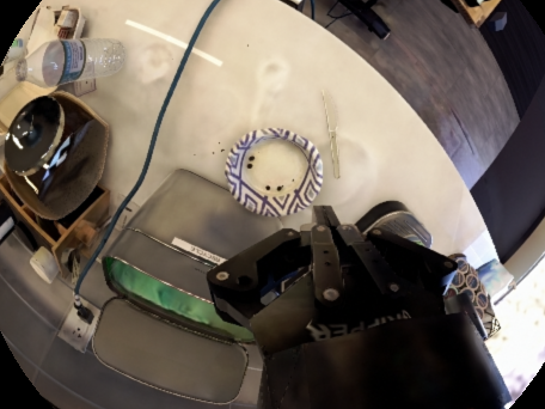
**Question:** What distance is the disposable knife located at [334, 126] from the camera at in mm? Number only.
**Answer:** 303

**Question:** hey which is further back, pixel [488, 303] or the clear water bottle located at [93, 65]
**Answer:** pixel [488, 303]

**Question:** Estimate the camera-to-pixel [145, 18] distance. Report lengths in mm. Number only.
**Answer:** 205

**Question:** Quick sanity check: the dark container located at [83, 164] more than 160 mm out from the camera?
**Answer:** Yes.

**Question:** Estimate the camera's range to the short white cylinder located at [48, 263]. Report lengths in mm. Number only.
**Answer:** 235

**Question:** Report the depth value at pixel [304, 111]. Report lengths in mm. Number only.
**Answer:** 296

